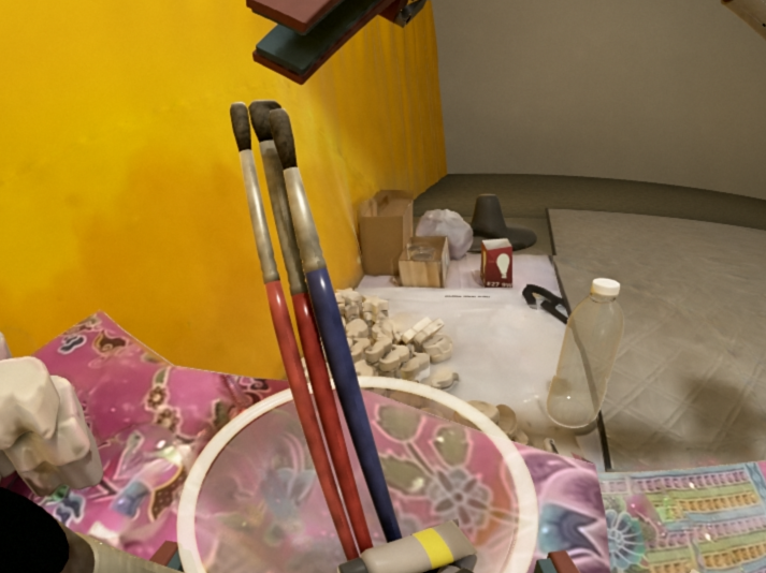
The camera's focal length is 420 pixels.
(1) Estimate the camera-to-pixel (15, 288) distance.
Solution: 27.0 centimeters
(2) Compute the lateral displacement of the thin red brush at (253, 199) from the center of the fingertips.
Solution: 2.7 centimeters left
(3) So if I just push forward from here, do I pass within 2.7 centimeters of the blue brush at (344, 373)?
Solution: No
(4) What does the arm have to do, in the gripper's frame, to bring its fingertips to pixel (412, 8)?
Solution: 1.5 centimeters right, 18.1 centimeters up, 8.5 centimeters forward
